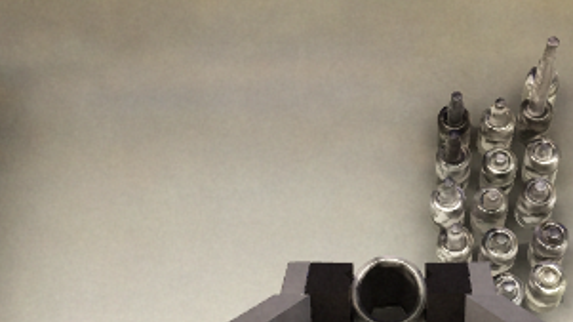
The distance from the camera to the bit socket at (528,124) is 36.3cm.
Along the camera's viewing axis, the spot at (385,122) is 39.3cm out.
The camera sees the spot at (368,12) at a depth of 41.8cm.
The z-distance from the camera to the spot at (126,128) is 40.8cm.
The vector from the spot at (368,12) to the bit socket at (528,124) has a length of 9.7cm.
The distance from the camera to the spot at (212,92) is 41.1cm.
